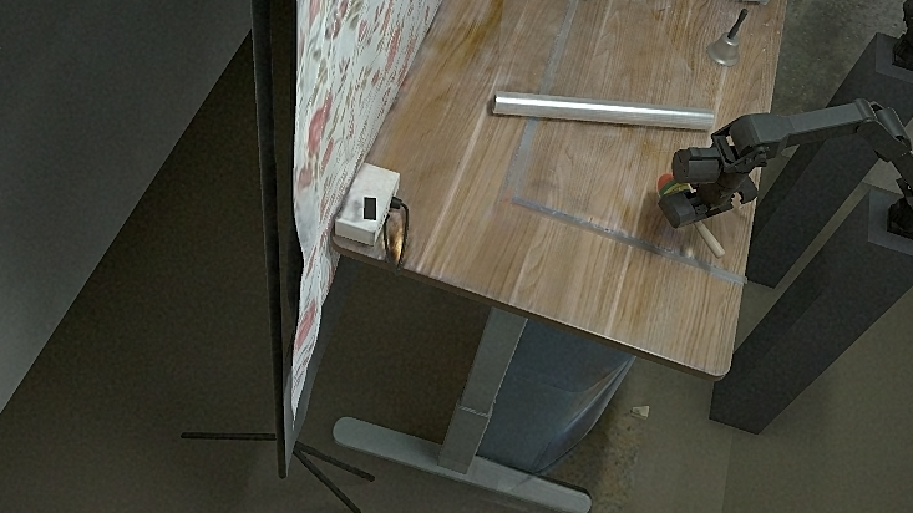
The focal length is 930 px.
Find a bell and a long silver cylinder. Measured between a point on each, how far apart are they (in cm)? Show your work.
Bell: pixel (718, 52), depth ≈ 202.8 cm
Long silver cylinder: pixel (501, 103), depth ≈ 181.6 cm
Difference across the image ≈ 49.6 cm
Depth difference = 202.8 − 181.6 = 21.2 cm
Straight-line distance = √(difference across the image² + depth difference²) = √(49.6² + 21.2²) = 53.9 cm
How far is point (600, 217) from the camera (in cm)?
175.0
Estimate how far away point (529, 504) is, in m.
2.335
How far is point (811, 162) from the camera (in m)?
2.384
